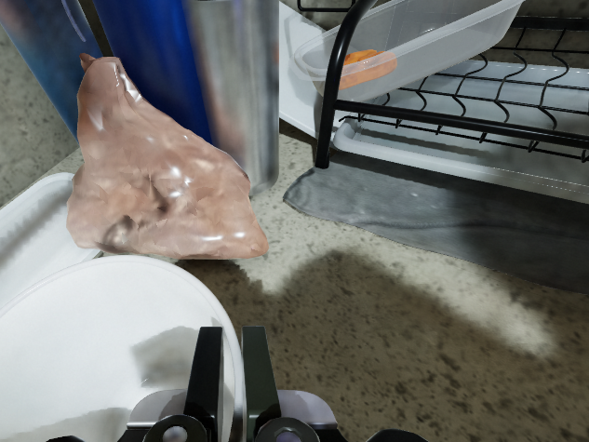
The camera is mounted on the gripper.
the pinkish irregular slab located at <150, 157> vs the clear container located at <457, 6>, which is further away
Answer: clear container
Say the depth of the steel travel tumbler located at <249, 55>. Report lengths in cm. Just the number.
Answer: 28.1
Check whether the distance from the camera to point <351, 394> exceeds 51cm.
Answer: no
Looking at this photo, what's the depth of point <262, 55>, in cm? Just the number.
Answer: 28.8
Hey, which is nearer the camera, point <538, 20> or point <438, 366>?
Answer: point <438, 366>
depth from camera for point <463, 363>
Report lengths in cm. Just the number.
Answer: 25.9
